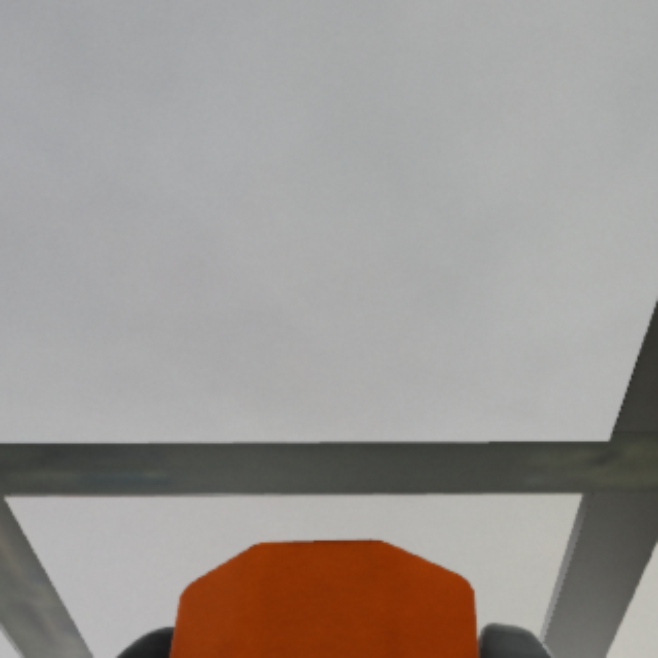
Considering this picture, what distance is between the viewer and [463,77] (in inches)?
3.23

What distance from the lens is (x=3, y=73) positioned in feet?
0.278

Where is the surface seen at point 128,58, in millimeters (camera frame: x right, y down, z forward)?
(-18, -24, 83)

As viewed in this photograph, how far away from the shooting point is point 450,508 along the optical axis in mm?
141

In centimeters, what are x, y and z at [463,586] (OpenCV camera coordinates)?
(1.3, 2.5, 9.0)

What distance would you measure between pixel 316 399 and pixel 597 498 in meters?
0.048

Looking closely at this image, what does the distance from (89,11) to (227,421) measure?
6.1cm

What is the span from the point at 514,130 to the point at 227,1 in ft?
0.095

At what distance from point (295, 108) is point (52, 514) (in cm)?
8.7

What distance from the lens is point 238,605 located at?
0.085 m

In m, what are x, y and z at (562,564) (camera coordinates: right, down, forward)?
(0.039, 0.040, 0.154)

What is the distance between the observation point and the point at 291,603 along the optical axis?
0.083 metres

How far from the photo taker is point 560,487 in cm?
13.6

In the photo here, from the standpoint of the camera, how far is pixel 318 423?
0.410 feet

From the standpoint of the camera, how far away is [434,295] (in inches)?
4.12

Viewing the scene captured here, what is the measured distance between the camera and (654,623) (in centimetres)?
17.0
